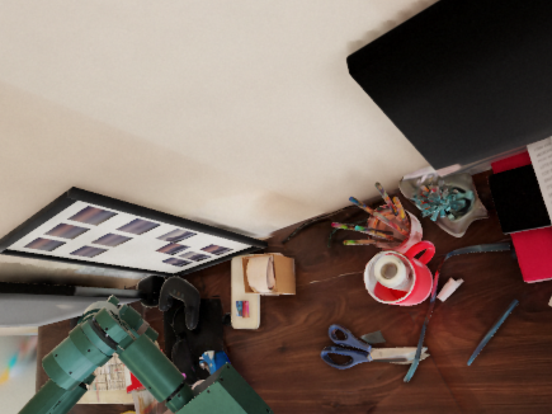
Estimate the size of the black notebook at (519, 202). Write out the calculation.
Physical size ≈ 8.9 cm
Edges: (510, 170), (527, 229)
Apparent size = √((527 - 510)² + (229 - 170)²) = 61 px
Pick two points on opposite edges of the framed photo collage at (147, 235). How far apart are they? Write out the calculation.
Physical size ≈ 47.0 cm
Edges: (28, 219), (256, 250)
Apparent size = √((256 - 28)² + (250 - 219)²) = 230 px
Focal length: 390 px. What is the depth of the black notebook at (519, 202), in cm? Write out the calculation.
Depth = focal length × physical size / apparent size = 390 × 8.9 / 61 = 56.9 cm
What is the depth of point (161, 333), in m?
1.100
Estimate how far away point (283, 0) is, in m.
0.312
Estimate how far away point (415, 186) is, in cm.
65.3
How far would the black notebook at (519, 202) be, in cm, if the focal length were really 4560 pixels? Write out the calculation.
Depth = focal length × physical size / apparent size = 4560 × 8.9 / 61 = 665.3 cm
